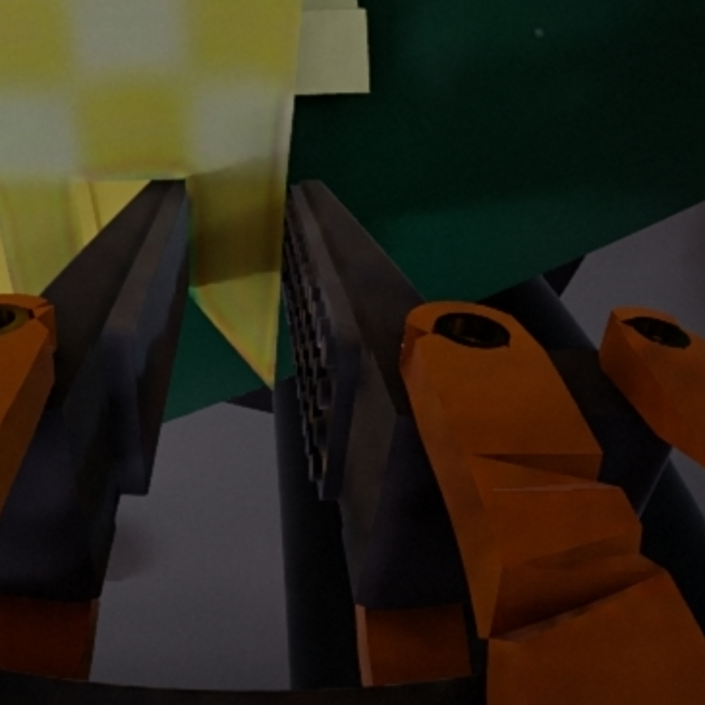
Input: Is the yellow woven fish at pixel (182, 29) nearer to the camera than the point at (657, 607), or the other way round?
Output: The point at (657, 607).
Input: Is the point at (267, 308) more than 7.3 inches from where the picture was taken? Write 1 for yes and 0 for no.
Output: 0
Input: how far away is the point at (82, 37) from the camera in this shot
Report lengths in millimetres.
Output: It's about 77 millimetres away.
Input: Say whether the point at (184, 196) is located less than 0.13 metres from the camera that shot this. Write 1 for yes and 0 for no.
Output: 1
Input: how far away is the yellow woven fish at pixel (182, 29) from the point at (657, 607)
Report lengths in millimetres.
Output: They're about 95 millimetres apart.
